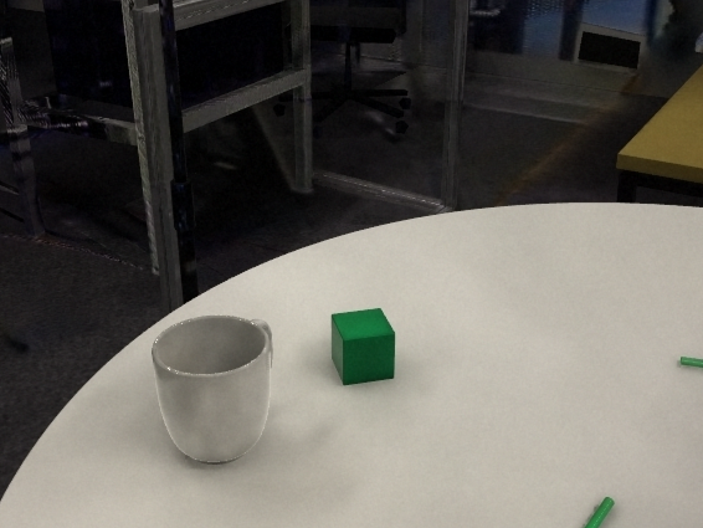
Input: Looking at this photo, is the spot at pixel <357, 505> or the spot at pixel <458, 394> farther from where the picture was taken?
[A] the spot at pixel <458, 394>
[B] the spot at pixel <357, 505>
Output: A
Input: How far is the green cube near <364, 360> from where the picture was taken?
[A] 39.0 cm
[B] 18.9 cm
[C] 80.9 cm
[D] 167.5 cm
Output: C
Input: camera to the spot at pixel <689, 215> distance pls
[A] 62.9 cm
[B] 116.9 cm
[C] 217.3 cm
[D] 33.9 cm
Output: B
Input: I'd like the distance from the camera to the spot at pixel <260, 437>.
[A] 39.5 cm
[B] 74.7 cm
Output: B
